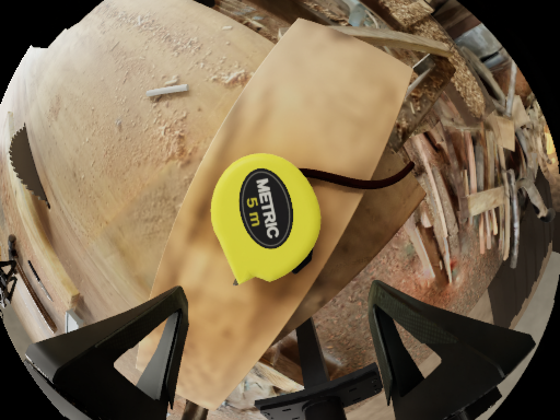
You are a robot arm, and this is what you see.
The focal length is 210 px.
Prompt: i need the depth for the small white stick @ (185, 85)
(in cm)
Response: 19.4 cm.

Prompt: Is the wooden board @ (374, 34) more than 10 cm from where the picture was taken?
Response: Yep.

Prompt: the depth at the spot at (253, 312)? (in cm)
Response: 17.5 cm.

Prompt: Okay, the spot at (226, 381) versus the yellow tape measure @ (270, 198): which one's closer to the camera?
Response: The yellow tape measure @ (270, 198).

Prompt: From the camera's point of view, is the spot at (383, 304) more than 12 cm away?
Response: Nope.

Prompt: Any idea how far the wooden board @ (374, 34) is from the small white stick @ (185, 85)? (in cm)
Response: 28.1 cm.

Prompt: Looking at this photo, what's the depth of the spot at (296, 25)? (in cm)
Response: 15.0 cm.

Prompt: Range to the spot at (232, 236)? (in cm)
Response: 13.2 cm.

